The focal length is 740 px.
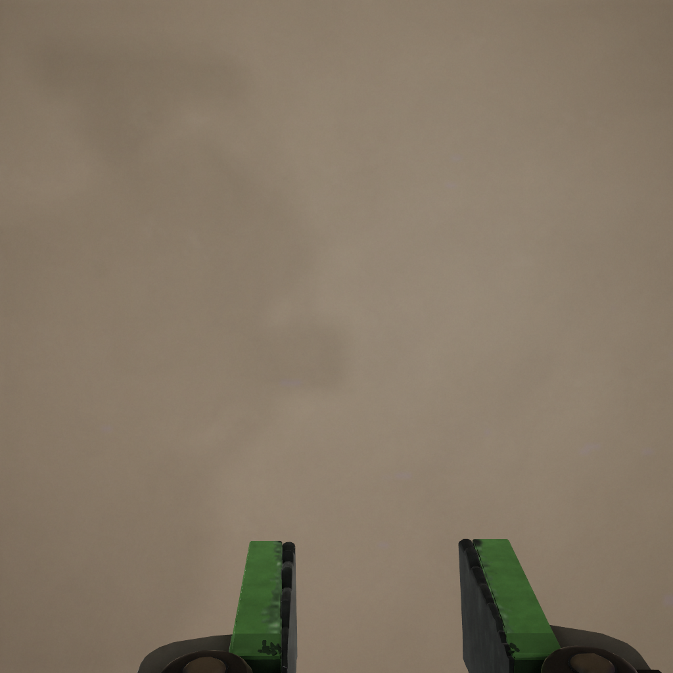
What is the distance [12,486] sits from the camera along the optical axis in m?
0.336

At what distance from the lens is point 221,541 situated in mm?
340

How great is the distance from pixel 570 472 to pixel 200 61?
24.1 cm

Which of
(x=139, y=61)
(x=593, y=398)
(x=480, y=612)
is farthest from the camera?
(x=593, y=398)

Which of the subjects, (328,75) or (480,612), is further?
(328,75)

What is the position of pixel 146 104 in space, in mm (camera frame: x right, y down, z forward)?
(-80, -98, 313)

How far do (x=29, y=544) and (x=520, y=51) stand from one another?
30.6 centimetres

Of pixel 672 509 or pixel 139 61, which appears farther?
pixel 672 509

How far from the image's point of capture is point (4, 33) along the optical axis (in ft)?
1.014

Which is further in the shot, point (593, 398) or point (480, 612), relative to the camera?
point (593, 398)

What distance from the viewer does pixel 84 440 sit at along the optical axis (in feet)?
1.094

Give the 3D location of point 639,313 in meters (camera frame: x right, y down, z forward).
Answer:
(0.133, -0.010, 0.326)

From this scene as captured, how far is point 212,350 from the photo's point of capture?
32.8cm

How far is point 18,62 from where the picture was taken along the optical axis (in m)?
0.311

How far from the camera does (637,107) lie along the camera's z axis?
31.4 cm

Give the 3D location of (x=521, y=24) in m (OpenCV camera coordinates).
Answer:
(0.077, -0.129, 0.309)

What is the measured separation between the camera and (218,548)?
13.41 inches

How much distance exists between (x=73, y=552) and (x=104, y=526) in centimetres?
1.9

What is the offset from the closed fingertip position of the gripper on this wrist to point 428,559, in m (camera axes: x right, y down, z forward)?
(0.035, 0.055, 0.205)

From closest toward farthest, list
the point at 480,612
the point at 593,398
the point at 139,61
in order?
the point at 480,612
the point at 139,61
the point at 593,398

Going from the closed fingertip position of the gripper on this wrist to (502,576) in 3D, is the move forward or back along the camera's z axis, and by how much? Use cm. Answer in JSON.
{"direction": "back", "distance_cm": 1.8}

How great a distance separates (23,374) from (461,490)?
20.2 centimetres

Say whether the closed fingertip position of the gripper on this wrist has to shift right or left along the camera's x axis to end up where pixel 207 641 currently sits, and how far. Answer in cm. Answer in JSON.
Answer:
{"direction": "left", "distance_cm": 2.6}

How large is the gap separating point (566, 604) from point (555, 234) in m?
0.170

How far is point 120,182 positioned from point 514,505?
22.5cm

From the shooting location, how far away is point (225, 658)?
92mm

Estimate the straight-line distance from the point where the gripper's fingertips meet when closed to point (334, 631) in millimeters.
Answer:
228
